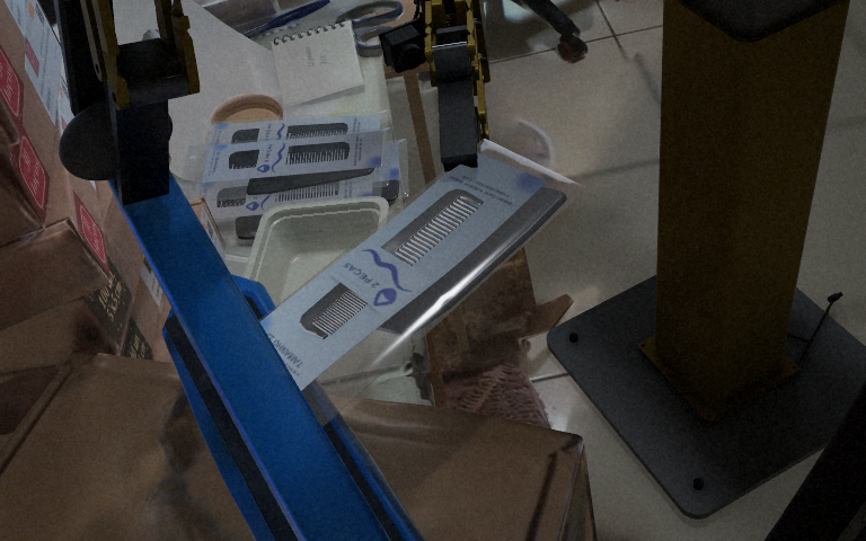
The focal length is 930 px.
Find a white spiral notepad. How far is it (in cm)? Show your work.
Position in the image: (328, 70)
Edges: (277, 73), (358, 53)
Span in pixels = √((358 - 277)² + (73 - 53)²) = 83 px
Real span ≈ 9.9 cm
Distance = focal length × real span / span in pixels = 930 × 9.9 / 83 = 110.9 cm
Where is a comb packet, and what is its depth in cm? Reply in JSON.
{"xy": [468, 224], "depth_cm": 51.8}
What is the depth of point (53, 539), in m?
0.55
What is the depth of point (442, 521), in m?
0.50
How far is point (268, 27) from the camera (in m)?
1.19
